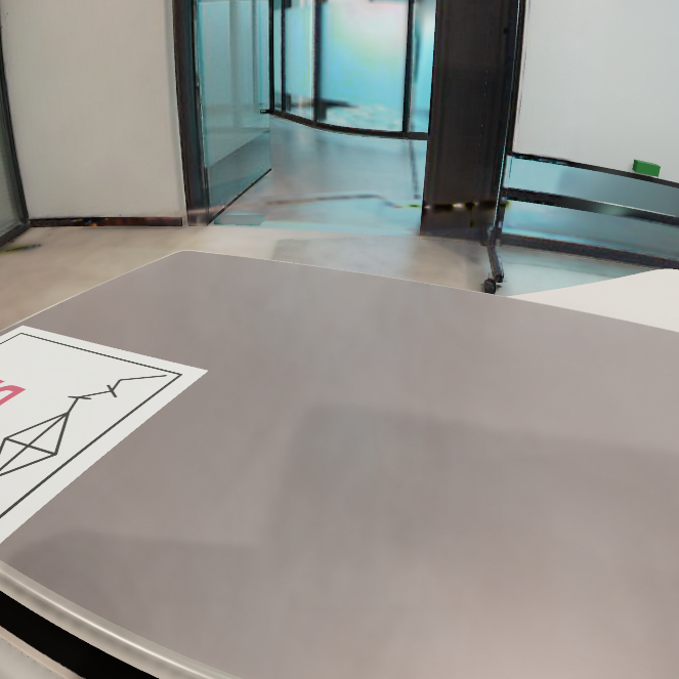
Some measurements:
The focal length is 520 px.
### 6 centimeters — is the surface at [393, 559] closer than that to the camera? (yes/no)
no

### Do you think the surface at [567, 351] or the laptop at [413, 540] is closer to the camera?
Looks like the laptop at [413, 540].

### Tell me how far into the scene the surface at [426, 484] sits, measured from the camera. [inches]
4.5 inches.

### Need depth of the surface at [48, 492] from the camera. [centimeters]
10.1 centimeters, roughly.

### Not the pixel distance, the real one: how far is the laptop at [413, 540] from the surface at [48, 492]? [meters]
It comes to 0.081 meters.

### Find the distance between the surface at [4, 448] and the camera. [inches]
Close to 4.4 inches.

